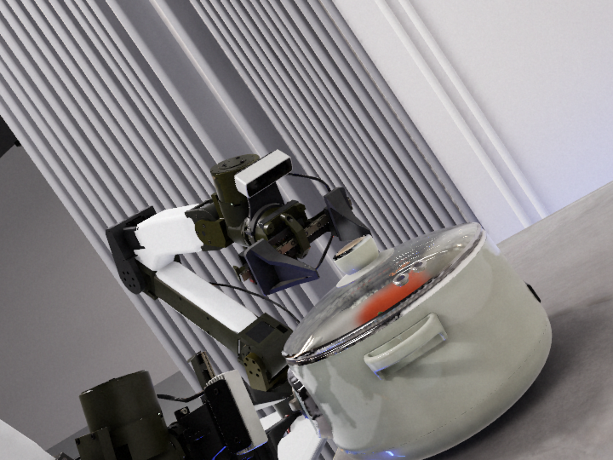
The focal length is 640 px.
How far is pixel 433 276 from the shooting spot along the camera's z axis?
1.797ft

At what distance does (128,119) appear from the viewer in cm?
203.5

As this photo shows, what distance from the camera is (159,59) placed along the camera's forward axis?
6.425 ft

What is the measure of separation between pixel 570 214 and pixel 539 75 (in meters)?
0.757

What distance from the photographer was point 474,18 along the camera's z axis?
165.9 centimetres

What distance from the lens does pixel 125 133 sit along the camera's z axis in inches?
80.94

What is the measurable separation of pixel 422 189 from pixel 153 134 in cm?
86.2

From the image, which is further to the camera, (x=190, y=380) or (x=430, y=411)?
(x=190, y=380)

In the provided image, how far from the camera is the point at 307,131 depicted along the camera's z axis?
6.141 ft

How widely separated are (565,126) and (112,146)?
1.350m

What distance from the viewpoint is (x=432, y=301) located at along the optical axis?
0.539 metres

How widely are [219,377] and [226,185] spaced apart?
28.0 cm

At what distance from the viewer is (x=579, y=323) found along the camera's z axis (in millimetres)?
647

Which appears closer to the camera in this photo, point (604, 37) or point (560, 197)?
point (604, 37)

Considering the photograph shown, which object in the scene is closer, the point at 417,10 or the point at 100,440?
the point at 100,440

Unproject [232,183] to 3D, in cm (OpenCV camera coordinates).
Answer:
(-8.8, -5.5, 75.6)

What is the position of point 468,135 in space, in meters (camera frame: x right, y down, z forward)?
(0.432, -0.251, 1.719)
